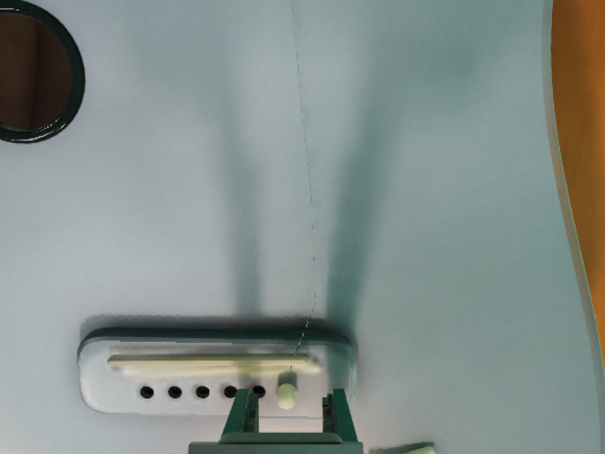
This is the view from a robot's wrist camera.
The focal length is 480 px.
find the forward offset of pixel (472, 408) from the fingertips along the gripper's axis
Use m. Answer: 0.019 m
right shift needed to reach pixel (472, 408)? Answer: Yes
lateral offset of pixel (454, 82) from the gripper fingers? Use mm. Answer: Right 57 mm
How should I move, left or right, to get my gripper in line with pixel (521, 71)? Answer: Right
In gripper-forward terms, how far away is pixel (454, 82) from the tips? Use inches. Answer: 0.7 in
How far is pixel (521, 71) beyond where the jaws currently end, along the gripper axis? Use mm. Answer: 18 mm
